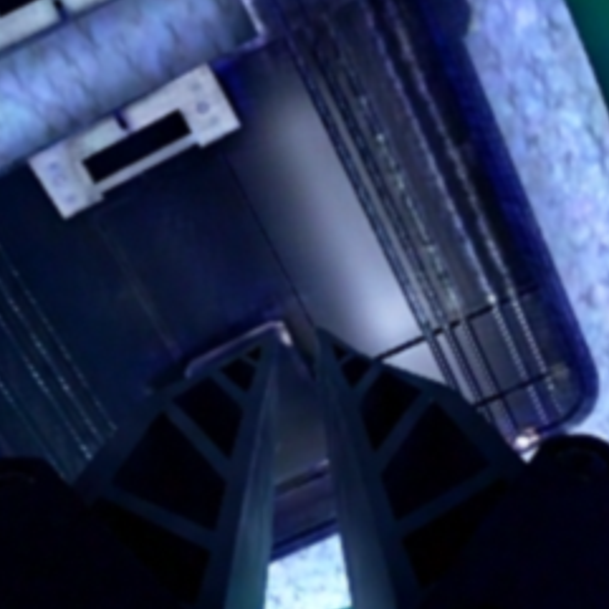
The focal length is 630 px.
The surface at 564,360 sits 18 cm from the camera.
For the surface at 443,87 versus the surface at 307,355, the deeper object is the surface at 307,355.
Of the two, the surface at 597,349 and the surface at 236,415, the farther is the surface at 597,349.
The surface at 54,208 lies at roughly 16 cm from the camera.
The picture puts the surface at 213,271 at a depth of 17 cm.
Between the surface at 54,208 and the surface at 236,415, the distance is 10 cm.
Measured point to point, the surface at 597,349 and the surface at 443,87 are 9 cm apart.
